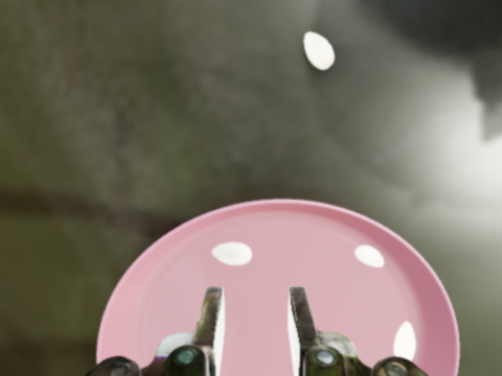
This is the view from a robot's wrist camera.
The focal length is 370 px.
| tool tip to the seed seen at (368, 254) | 3 in |
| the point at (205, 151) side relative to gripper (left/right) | Left |
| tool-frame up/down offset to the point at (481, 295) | Down: 1 in |
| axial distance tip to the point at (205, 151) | 2 in |
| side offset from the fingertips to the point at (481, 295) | Right: 5 in |
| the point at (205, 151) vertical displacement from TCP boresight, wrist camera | Up: 2 in |
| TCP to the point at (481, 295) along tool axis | 2 in |
